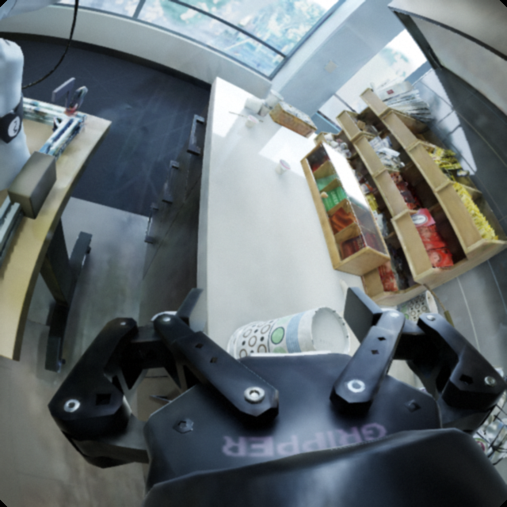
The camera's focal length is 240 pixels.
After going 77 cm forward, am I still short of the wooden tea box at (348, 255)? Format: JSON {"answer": false}
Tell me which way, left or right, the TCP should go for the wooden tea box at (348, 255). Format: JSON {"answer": "right"}
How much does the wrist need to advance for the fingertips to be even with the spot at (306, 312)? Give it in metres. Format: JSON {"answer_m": 0.066}
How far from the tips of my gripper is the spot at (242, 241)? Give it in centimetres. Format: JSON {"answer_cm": 24.5}
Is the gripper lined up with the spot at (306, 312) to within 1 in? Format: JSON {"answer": false}
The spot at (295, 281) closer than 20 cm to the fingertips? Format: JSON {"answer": false}
